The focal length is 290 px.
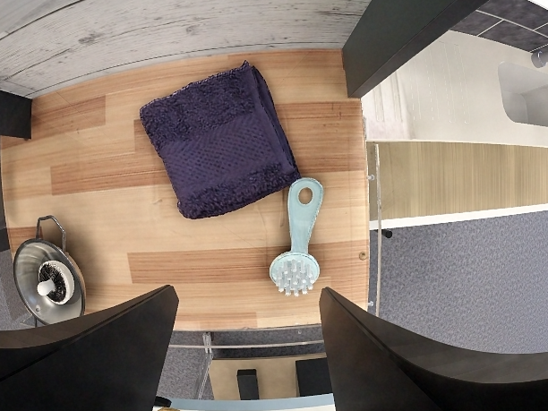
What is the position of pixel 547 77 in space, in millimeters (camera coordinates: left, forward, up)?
(-370, 245, 173)

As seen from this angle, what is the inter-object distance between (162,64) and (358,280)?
0.871 feet

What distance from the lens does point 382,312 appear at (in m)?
0.894

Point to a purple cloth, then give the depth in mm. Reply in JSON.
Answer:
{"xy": [222, 135], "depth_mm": 229}

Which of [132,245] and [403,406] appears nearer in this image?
[403,406]

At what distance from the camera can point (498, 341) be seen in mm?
932

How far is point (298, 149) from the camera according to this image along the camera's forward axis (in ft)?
0.792

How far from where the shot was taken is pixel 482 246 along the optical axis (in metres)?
0.880

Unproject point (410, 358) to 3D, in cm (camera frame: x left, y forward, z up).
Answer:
(-2.4, 4.3, -2.7)

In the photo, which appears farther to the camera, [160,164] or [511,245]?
[511,245]

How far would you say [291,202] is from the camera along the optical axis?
0.243 m

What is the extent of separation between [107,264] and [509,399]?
0.978 ft

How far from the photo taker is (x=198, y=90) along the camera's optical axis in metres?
0.225

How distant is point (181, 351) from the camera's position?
895mm

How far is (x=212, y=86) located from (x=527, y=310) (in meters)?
1.511

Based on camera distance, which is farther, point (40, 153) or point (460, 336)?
point (460, 336)

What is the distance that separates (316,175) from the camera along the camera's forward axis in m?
0.244
